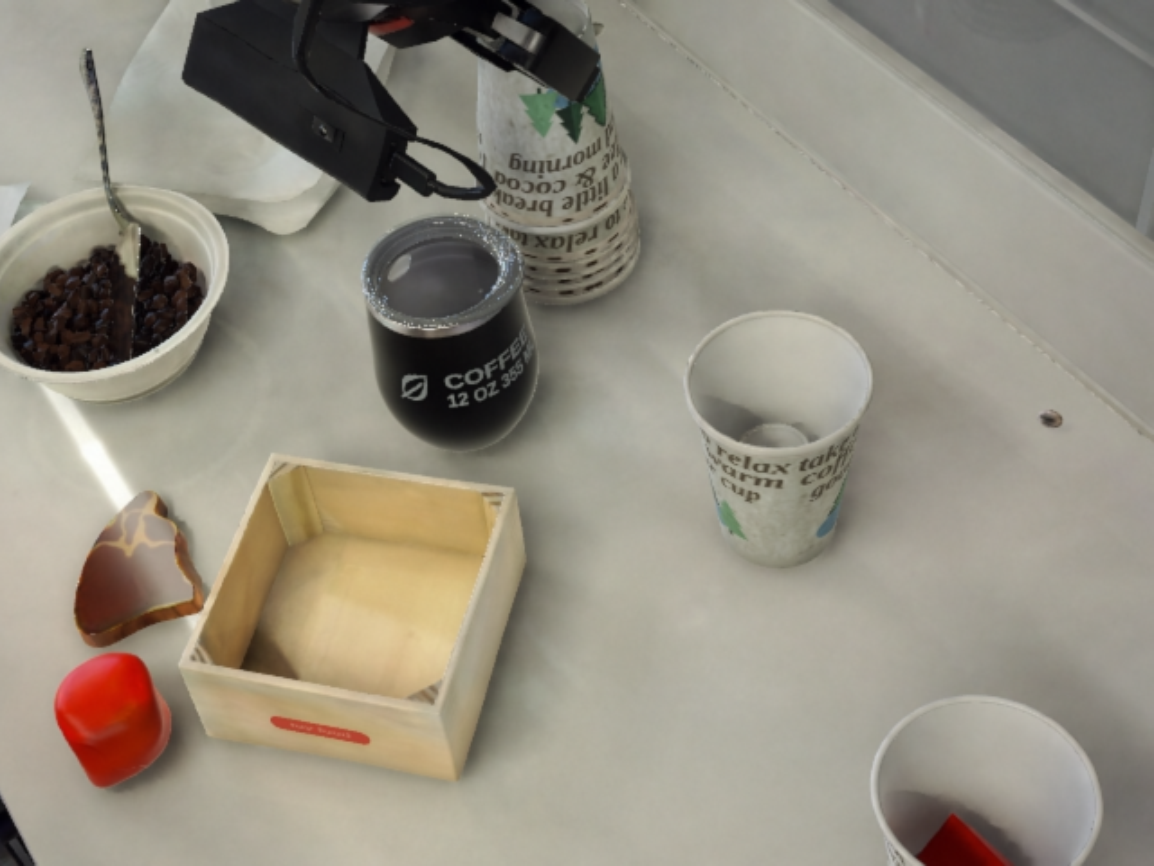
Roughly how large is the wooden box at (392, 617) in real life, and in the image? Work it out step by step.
Actual size ~ 14.5 cm
Edges: (213, 584), (501, 637)
Size in pixels = sqrt((501 - 213)**2 + (637 - 584)**2) = 293 px
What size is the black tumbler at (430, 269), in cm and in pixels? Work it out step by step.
Actual size ~ 8.5 cm
Edges: (362, 269), (524, 269)
Size in pixels = 524 - 362 = 162 px
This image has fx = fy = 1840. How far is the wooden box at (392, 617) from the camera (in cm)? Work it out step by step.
Distance from the camera = focal length * actual size / size in pixels = 1840 * 14.5 / 293 = 91.1 cm
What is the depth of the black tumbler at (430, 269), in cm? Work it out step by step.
Distance from the camera = focal length * actual size / size in pixels = 1840 * 8.5 / 162 = 96.5 cm
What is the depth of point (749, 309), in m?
1.060
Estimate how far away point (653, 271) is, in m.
1.088
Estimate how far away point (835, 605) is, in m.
0.928
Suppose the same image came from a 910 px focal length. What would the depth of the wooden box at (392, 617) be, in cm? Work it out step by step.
Distance from the camera = focal length * actual size / size in pixels = 910 * 14.5 / 293 = 45.0 cm
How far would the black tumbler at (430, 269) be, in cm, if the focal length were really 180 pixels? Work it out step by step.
Distance from the camera = focal length * actual size / size in pixels = 180 * 8.5 / 162 = 9.4 cm
